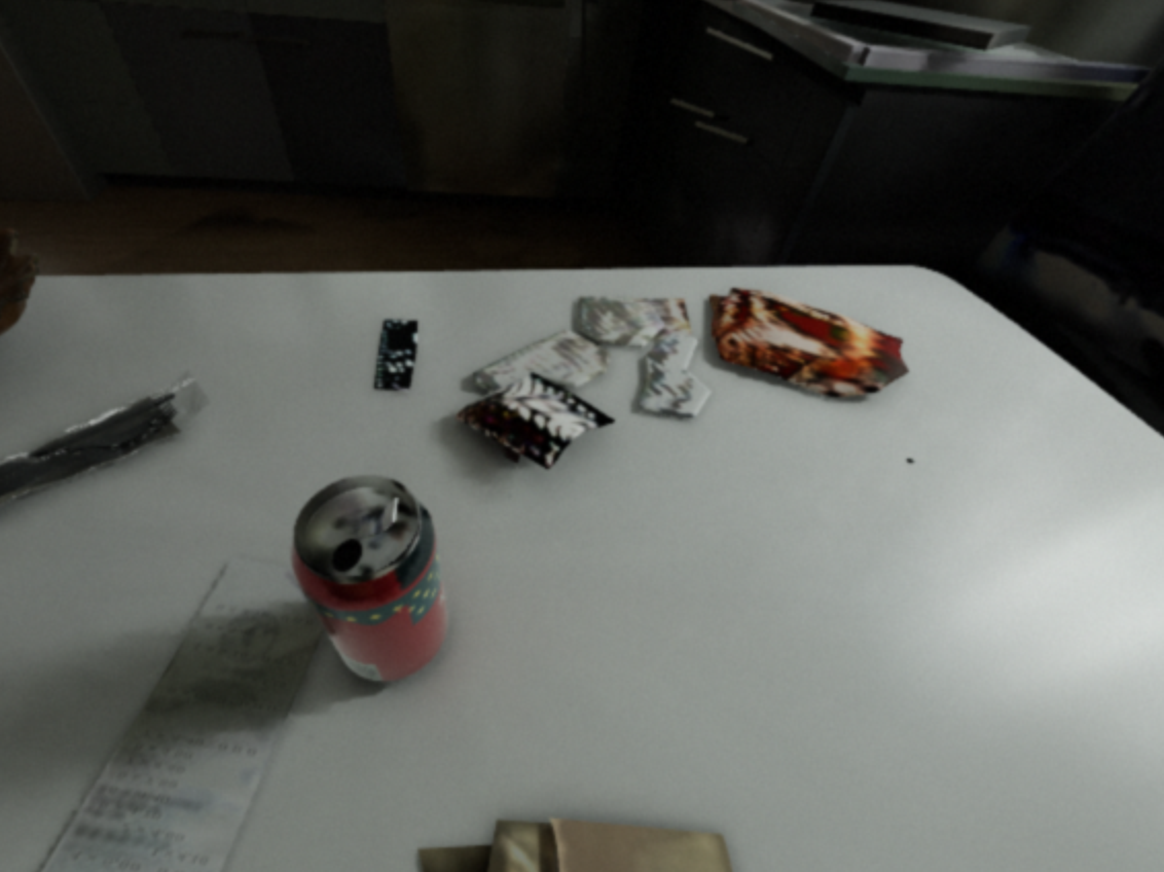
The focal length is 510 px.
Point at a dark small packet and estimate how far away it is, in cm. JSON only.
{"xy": [541, 432], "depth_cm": 39.9}
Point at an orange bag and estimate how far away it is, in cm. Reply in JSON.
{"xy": [809, 358], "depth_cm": 51.3}
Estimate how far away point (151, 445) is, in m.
0.403
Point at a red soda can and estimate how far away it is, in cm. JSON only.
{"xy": [336, 556], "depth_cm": 22.2}
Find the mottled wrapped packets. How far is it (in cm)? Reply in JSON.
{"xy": [655, 321], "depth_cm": 55.4}
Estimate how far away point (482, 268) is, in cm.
202.3
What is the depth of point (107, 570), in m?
0.332
